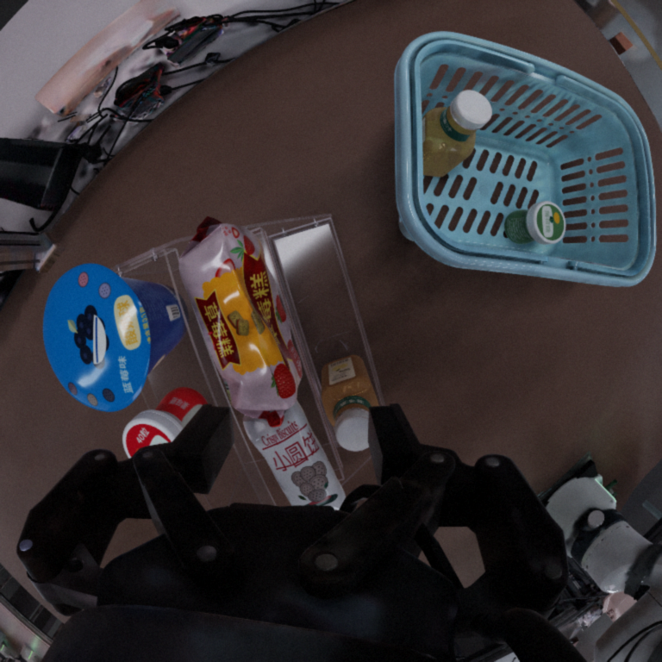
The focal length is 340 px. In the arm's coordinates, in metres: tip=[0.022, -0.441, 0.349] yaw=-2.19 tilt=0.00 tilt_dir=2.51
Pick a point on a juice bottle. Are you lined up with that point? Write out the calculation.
Juice bottle: at (349, 390)
Spot straight below the gripper: (316, 326)
Gap right in the picture ≈ 0.036 m
Gap up in the picture ≈ -0.049 m
Picture right, in the arm's axes = (cos(yaw), sin(yaw)) = (cos(-2.19), sin(-2.19)) = (-0.580, -0.814)
Picture up, in the arm's axes = (-sin(yaw), cos(yaw)) = (0.814, -0.580)
Move = gap right × picture right + gap up × picture up = 0.036 × (-0.580, -0.814) + (-0.049) × (0.814, -0.580) = (-0.061, -0.001) m
Goal = tip + move = (0.022, -0.441) + (-0.061, -0.001) = (-0.039, -0.442) m
Distance to move = √((-0.061)² + (-0.001)²) = 0.061 m
Lined up (within 0.02 m)? 0.061 ≥ 0.02, so no
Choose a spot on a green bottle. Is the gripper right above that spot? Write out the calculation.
Green bottle: at (543, 224)
Spot straight below the gripper: (316, 326)
Gap right in the picture ≈ 0.280 m
Gap up in the picture ≈ 0.138 m
Picture right, in the arm's axes = (cos(yaw), sin(yaw)) = (cos(-2.19), sin(-2.19)) = (-0.580, -0.814)
Picture up, in the arm's axes = (-sin(yaw), cos(yaw)) = (0.814, -0.580)
Move = gap right × picture right + gap up × picture up = 0.280 × (-0.580, -0.814) + 0.138 × (0.814, -0.580) = (-0.050, -0.308) m
Goal = tip + move = (0.022, -0.441) + (-0.050, -0.308) = (-0.028, -0.749) m
Distance to move = √((-0.050)² + (-0.308)²) = 0.312 m
Lined up (within 0.02 m)? 0.312 ≥ 0.02, so no
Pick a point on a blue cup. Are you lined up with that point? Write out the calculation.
Blue cup: at (119, 352)
Spot straight below the gripper: (316, 326)
Gap right in the picture ≈ -0.114 m
Gap up in the picture ≈ 0.031 m (as if seen from straight overhead; perspective puts the point's pixel below the landing spot)
Picture right, in the arm's axes = (cos(yaw), sin(yaw)) = (cos(-2.19), sin(-2.19)) = (-0.580, -0.814)
Picture up, in the arm's axes = (-sin(yaw), cos(yaw)) = (0.814, -0.580)
Move = gap right × picture right + gap up × picture up = -0.114 × (-0.580, -0.814) + 0.031 × (0.814, -0.580) = (0.091, 0.075) m
Goal = tip + move = (0.022, -0.441) + (0.091, 0.075) = (0.113, -0.366) m
Distance to move = √(0.091² + 0.075²) = 0.118 m
Lined up (within 0.02 m)? 0.118 ≥ 0.02, so no
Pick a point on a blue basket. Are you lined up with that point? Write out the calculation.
Blue basket: at (418, 53)
Spot straight below the gripper: (316, 326)
Gap right in the picture ≈ 0.102 m
Gap up in the picture ≈ 0.286 m
Picture right, in the arm's axes = (cos(yaw), sin(yaw)) = (cos(-2.19), sin(-2.19)) = (-0.580, -0.814)
Picture up, in the arm's axes = (-sin(yaw), cos(yaw)) = (0.814, -0.580)
Move = gap right × picture right + gap up × picture up = 0.102 × (-0.580, -0.814) + 0.286 × (0.814, -0.580) = (0.174, -0.249) m
Goal = tip + move = (0.022, -0.441) + (0.174, -0.249) = (0.196, -0.690) m
Distance to move = √(0.174² + (-0.249)²) = 0.304 m
Lined up (within 0.02 m)? 0.304 ≥ 0.02, so no
